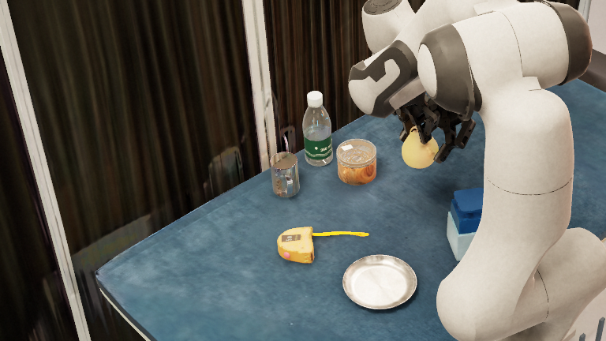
How far away from the viewer does the clear bottle at (x=320, y=141) sit? (Unit: centimeters)
=> 203 cm
What's the distance from my viewpoint to the silver plate at (x=362, y=286)? (Unit: centimeters)
=> 180 cm
the camera and point (x=415, y=218) less than 400 cm apart? Answer yes or no.
=> Yes
does the yellow tape measure at (x=298, y=251) sit further than 90 cm away from the lens
Answer yes or no.
=> Yes
From this vantage point, how far off is point (x=470, y=178)? (Unit: centimeters)
=> 202 cm
What's the depth of the silver metal pitcher at (x=282, y=185) in this frame? (Unit: centimeters)
=> 199 cm
Length of the straight line joining the clear bottle at (x=320, y=141) and the yellow tape measure at (x=298, y=251)? (Unit: centimeters)
=> 29 cm
What's the camera depth reading for point (x=312, y=148)? (Unit: centimeters)
=> 205 cm
